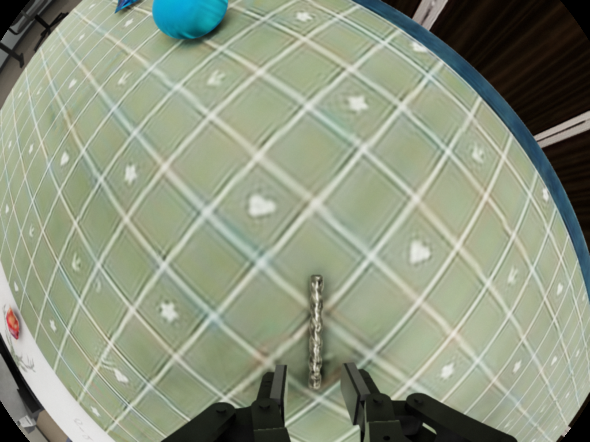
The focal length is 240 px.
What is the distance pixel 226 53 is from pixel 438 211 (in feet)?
0.66

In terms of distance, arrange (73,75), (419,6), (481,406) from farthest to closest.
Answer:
1. (419,6)
2. (73,75)
3. (481,406)

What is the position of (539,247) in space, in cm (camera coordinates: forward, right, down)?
(14.1, 23.5, 2.5)

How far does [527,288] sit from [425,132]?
17.5cm

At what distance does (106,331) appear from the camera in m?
0.14

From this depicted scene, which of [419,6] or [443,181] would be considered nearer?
[443,181]

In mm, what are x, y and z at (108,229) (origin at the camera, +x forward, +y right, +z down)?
(145, -146, 7)

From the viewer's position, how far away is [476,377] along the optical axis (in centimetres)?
13.4

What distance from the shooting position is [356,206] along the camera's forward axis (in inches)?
5.70

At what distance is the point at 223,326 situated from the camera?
140mm

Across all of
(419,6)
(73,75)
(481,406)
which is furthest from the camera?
(419,6)

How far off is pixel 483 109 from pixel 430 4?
44.1 cm

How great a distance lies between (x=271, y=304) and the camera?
0.464 feet

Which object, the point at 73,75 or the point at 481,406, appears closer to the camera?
the point at 481,406

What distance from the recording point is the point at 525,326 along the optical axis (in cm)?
13.6

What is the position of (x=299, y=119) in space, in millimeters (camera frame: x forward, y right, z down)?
(149, 3, -68)

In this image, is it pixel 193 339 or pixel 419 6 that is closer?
pixel 193 339

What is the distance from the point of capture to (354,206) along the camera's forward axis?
14.5cm

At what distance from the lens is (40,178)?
5.91 inches

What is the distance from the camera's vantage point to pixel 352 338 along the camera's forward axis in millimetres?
139

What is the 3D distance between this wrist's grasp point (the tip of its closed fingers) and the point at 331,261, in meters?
0.07

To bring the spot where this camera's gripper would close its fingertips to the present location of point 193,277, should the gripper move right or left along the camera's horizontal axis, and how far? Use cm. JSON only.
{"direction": "left", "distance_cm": 7.9}

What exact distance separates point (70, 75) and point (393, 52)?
0.36 meters

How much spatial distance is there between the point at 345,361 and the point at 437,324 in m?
0.07

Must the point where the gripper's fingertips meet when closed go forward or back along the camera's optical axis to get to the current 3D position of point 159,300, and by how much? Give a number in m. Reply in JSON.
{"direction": "forward", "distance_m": 0.023}

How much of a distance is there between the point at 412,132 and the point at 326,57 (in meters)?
0.09

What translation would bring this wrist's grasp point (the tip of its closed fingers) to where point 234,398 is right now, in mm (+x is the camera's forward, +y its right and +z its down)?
(18, -56, 35)
